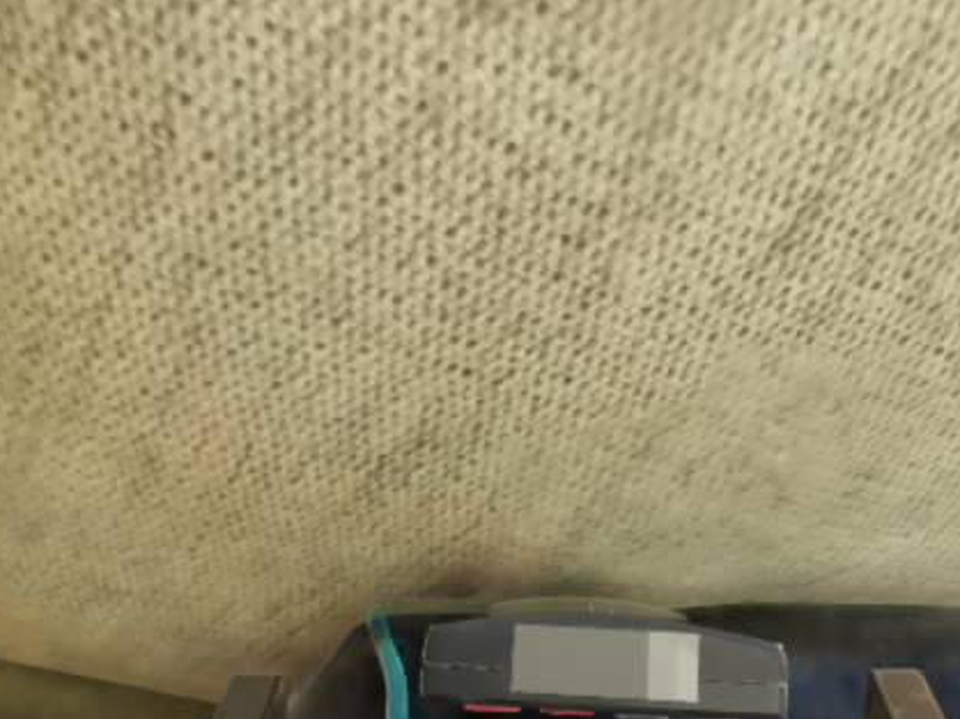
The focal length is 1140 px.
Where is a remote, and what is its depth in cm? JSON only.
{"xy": [563, 648], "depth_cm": 14.7}
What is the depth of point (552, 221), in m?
0.18
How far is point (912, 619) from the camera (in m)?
0.30
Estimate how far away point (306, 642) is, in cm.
31.2
